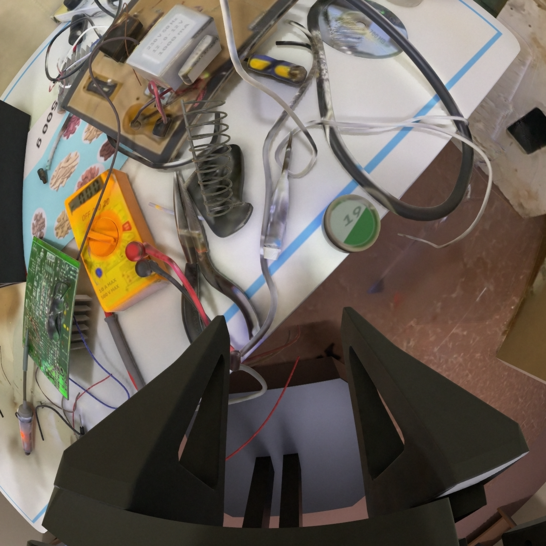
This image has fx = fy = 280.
Q: Please tell me the depth of the soldering iron stand at (x=226, y=171) as seen from the camera. I need it in mm. Tell me briefly.
A: Looks like 244 mm.
Q: Quick one: depth of the green circuit board at (x=56, y=327), in mm? Tell me briefly.
A: 228 mm from the camera.
Q: How far from the camera would you say the short round cylinder at (x=358, y=224) is, in mm? Tell me briefly.
A: 227 mm, roughly.
Q: I'm wondering how far the dark handled pliers at (x=194, y=253) is from the soldering iron stand at (x=226, y=171). I need it in mm. Tell me briefly.
A: Close to 81 mm.
Q: For the translucent tester screwdriver at (x=279, y=214) and pixel (x=305, y=335), which is farther from the camera? Answer in a sentence.
A: Pixel (x=305, y=335) is the farther one.
Q: how far behind the dark handled pliers at (x=194, y=253), depth-wise, is pixel (x=429, y=206), in mm? Answer in a sentence.
A: It's 750 mm farther away.
